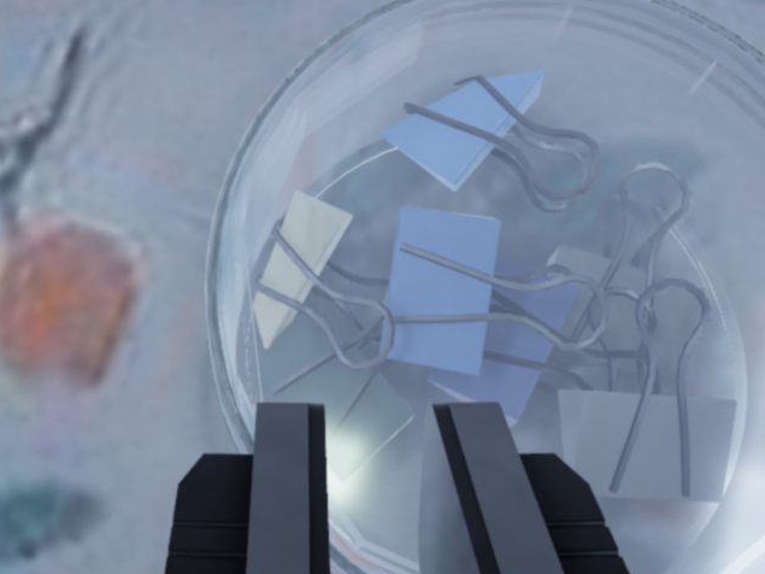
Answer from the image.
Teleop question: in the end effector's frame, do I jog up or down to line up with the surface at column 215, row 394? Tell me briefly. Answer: Move down.
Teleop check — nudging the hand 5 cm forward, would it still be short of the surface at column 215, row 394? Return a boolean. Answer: true
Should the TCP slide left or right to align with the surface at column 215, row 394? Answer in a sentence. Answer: To grasp the surface at column 215, row 394, the jaws have to slide left.
